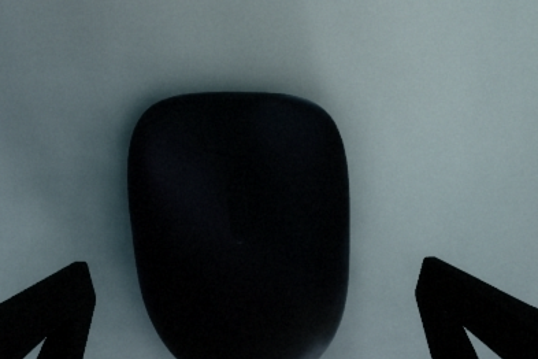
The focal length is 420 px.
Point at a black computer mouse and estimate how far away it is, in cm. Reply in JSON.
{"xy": [234, 180], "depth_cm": 10.7}
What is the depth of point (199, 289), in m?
0.12
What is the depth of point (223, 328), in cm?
12.6
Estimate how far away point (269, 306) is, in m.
0.12
